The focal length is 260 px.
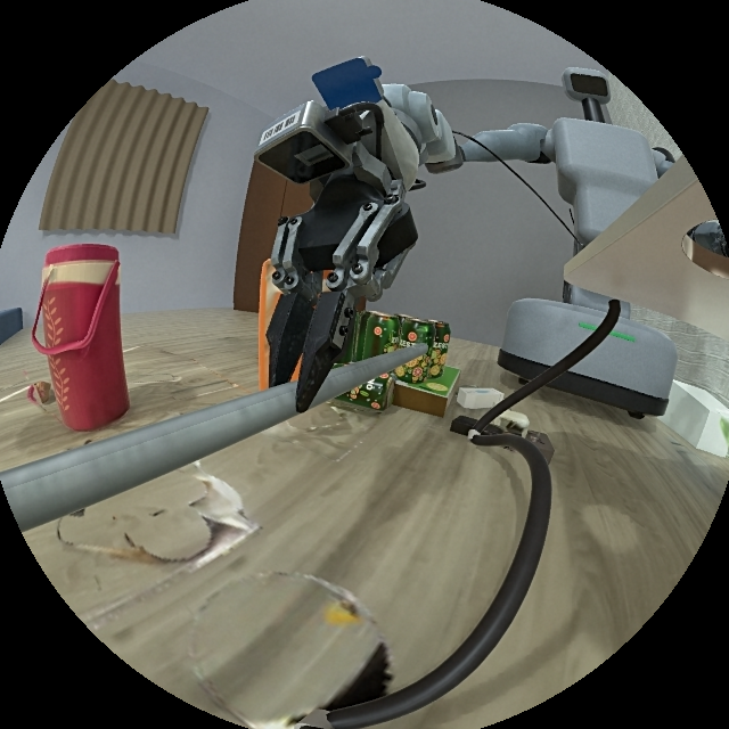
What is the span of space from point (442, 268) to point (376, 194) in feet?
5.909

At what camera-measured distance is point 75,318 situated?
0.591ft

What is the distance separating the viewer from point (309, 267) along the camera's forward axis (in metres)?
0.163

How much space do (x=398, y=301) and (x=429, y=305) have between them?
254mm

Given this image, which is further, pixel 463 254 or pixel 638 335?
pixel 463 254

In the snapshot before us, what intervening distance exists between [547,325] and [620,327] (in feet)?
0.658

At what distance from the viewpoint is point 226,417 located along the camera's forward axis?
86 mm

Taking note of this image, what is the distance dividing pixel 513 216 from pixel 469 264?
494mm

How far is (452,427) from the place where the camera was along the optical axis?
1.296 feet

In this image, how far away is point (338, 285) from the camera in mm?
125

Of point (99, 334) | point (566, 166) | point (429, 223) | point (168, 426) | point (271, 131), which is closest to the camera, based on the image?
point (168, 426)

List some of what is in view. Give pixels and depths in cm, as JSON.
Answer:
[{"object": "white glue box", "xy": [476, 396], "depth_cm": 49.6}, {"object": "red thermos jug", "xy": [80, 395], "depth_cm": 19.9}, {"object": "flat carton", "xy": [434, 394], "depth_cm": 44.7}]

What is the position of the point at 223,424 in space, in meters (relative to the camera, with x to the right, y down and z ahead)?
(-0.051, 0.022, 0.084)

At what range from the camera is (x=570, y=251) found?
1275mm

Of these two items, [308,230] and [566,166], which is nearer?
[308,230]

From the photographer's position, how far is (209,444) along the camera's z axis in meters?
0.077

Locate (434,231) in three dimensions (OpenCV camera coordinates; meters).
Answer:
(0.515, -0.975, 1.721)

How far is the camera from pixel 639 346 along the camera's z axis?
37.4cm
